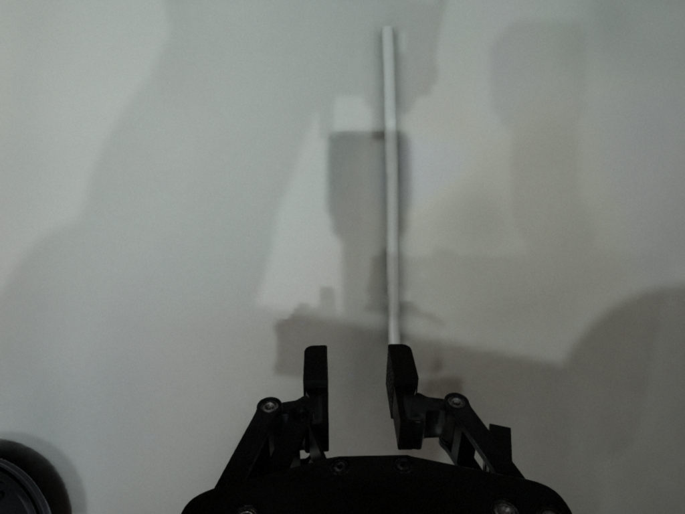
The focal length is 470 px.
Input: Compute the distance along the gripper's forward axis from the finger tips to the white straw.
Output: 15.0 cm.
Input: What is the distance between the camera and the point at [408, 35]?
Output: 28.8 cm.
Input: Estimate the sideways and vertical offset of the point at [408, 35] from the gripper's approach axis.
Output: 4.2 cm to the right; 10.3 cm up.
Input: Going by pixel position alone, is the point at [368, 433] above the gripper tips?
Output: No.
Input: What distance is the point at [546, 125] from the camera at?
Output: 28.9 cm.
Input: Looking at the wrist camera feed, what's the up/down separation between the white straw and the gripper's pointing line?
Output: 6.6 cm up.
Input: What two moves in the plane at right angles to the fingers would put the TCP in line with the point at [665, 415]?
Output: 19.0 cm to the right; 9.9 cm down.
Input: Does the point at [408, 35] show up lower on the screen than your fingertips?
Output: No.
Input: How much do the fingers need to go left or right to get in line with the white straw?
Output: 2.9 cm to the right.
